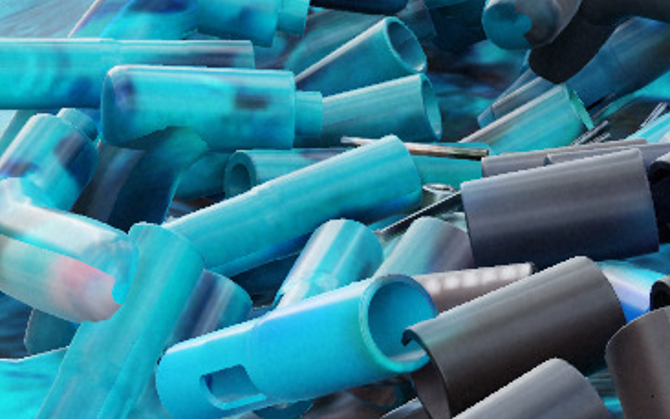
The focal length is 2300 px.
Operator: How far is the spot at <238, 246> located from the spot at <8, 385>?
A. 48 mm
B. 99 mm
Robot: B. 99 mm
Operator: Estimate the camera's range to the spot at <561, 268>.
A. 680 mm
B. 1099 mm
Robot: A. 680 mm
Operator: How much farther off is the spot at <10, 57> than the spot at <79, 368>?
A. 142 mm
B. 226 mm
Robot: A. 142 mm
Operator: the camera and the spot at <238, 246> less than 530 mm apart?
A. Yes
B. No
Robot: B. No
Operator: Give the depth of the spot at <8, 385> relative to the camera.
A. 401 mm
B. 848 mm
Robot: B. 848 mm
Operator: How far is the spot at <194, 214> from where the picture was taken?
A. 304 mm
B. 510 mm
C. 858 mm
D. 181 mm
Robot: C. 858 mm
Operator: Estimate the real-world distance between the spot at <10, 57> and the spot at <561, 268>.
A. 584 mm
B. 324 mm
Robot: B. 324 mm
Operator: Can you measure the spot at <79, 368> to the spot at <194, 214>?
A. 396 mm
B. 98 mm
C. 197 mm
D. 49 mm
Robot: B. 98 mm
